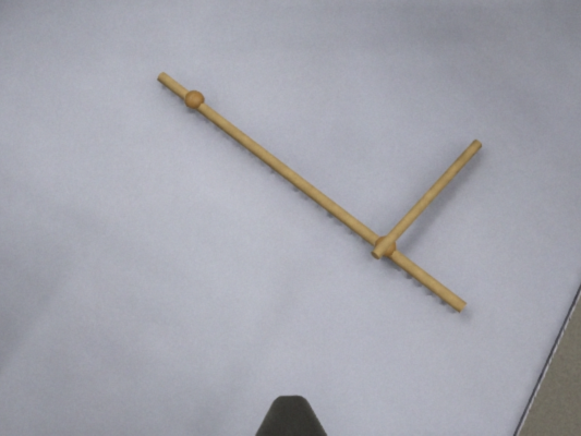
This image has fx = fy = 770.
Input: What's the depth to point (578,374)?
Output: I'd estimate 35.4 in.
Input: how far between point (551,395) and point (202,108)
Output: My estimate is 31.7 in.
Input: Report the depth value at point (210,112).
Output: I'd estimate 7.5 in.
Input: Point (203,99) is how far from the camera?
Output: It's about 7.6 in away.
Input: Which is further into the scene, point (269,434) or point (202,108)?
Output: I'd go with point (202,108).
